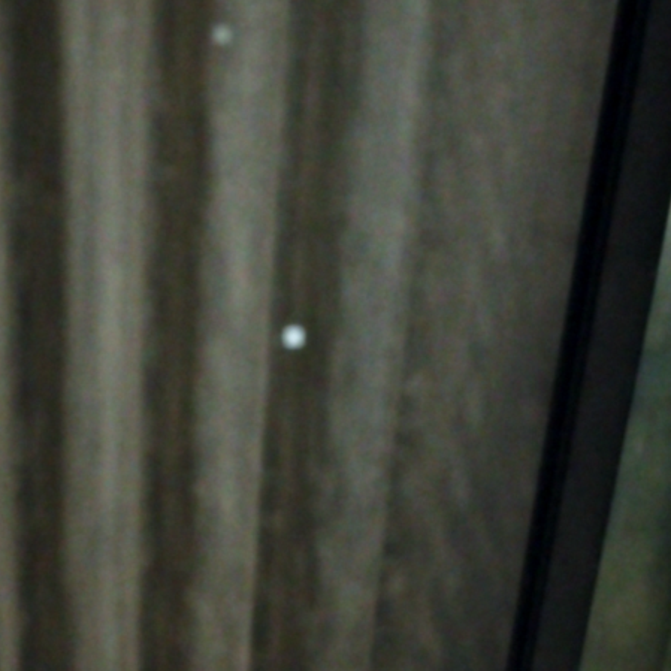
What distance is the spot at pixel (644, 238) from the camera at?
1.81 metres

Is the spot at pixel (535, 649) or the spot at pixel (118, 314) the nearer one?
the spot at pixel (118, 314)

Could you estimate how far the spot at pixel (296, 643) is from the camera?
2.22 metres

